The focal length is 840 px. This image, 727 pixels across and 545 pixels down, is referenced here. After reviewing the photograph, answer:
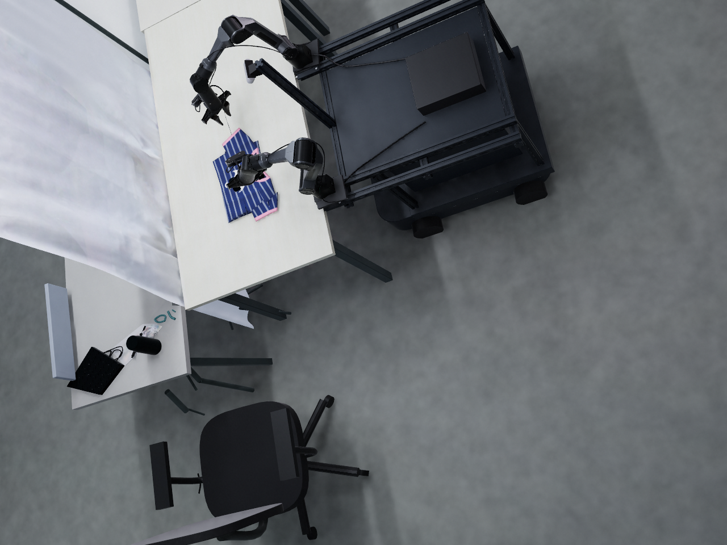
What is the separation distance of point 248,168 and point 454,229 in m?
1.191

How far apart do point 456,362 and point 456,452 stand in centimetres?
38.8

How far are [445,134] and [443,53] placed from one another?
30.6 cm

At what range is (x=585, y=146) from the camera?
3.649m

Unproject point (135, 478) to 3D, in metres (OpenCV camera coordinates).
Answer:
(-1.161, 1.048, 4.261)

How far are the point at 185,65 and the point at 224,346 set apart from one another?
1.385 metres

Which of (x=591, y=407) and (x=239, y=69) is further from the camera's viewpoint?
(x=239, y=69)

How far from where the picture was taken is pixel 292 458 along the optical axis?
3133 millimetres

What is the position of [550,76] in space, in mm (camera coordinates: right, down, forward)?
(848, -889, 3792)

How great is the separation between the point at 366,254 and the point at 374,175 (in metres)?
0.787

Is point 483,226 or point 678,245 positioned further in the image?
point 483,226

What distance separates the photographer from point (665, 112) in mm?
3535

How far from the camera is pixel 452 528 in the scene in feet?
11.551

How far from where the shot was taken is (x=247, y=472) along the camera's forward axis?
3.447 m

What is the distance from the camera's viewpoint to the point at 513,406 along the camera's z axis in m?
3.528

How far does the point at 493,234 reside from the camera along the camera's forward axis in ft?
12.261

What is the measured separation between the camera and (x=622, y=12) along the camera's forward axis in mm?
3716

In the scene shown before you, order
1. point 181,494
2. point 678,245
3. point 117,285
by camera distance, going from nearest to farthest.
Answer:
point 678,245 → point 117,285 → point 181,494

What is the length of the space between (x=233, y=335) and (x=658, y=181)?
213.3cm

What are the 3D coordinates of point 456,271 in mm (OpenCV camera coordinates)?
(419, -4, 3774)

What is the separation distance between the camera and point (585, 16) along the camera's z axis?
149.08 inches

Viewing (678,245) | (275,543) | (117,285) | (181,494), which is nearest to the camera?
(678,245)
